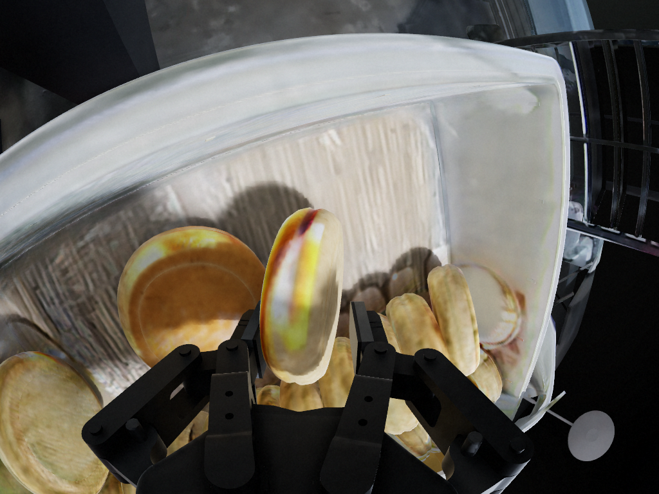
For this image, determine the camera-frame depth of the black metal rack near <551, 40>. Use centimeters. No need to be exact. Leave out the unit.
47
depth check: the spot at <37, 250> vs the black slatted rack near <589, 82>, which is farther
black slatted rack near <589, 82>
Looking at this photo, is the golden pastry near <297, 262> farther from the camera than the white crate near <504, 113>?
no
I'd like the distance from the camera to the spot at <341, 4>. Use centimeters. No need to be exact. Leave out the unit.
89
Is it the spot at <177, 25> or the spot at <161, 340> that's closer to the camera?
spot at <161, 340>
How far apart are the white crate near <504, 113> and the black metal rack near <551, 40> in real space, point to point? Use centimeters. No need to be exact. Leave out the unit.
72
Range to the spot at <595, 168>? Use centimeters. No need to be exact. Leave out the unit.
69
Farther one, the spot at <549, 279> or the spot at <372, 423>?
spot at <549, 279>
